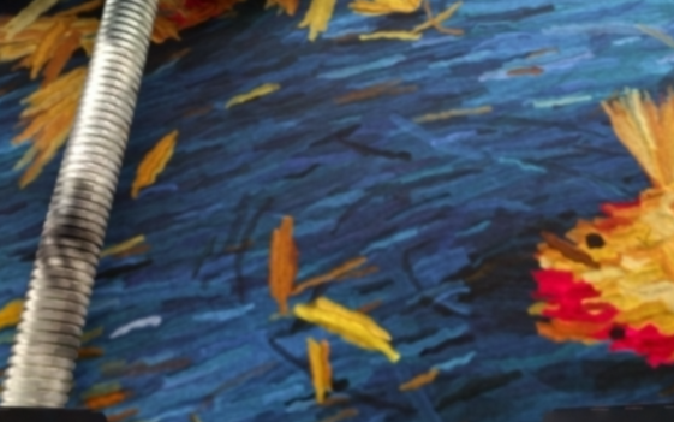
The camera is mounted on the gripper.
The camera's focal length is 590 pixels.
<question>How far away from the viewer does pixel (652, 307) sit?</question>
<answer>17.7 centimetres</answer>
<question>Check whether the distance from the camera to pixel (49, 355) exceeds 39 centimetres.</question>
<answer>No</answer>
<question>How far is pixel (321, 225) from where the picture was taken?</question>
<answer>19.7 centimetres</answer>
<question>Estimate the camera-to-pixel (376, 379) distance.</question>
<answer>17.8 centimetres</answer>
